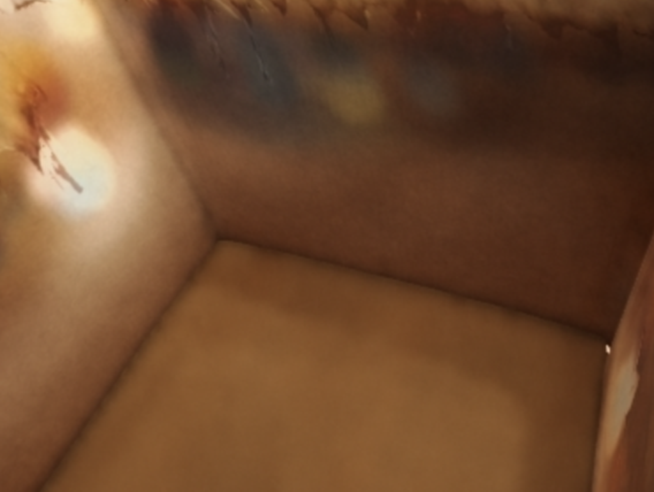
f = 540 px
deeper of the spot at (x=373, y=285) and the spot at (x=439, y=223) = spot at (x=373, y=285)
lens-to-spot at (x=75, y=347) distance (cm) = 47.9
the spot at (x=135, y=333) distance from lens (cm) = 53.8
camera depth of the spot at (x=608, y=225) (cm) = 35.6
